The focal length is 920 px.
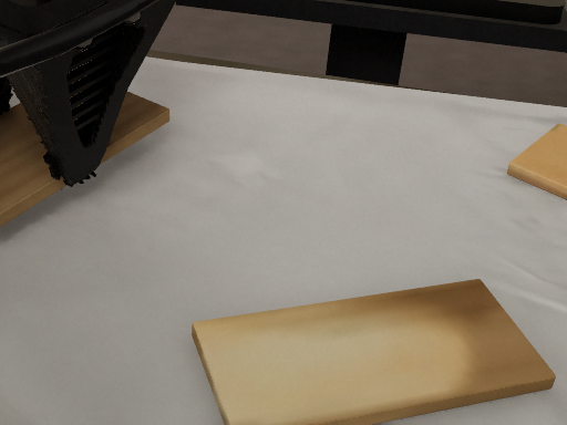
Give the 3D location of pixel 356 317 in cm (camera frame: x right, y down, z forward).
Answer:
(2.2, 3.2, 28.3)

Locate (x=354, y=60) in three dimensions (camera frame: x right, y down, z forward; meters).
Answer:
(0.040, -0.086, 0.519)

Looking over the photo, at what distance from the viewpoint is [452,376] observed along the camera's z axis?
0.265 metres

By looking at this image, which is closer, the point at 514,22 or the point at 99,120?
the point at 99,120

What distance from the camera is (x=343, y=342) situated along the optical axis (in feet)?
0.897

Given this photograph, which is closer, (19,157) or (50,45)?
(50,45)

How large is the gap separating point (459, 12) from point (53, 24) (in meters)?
0.281

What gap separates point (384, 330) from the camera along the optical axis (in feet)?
0.917

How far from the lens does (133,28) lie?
30.2cm

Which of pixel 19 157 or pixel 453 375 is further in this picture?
pixel 19 157

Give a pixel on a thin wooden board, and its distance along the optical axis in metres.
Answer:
(380, 377), 0.262 metres

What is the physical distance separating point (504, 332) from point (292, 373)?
0.070m

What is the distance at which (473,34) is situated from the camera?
1.586ft

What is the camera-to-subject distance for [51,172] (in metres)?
0.312

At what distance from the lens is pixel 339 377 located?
26.1cm

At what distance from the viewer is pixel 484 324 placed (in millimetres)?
286

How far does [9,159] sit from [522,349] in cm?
18.5
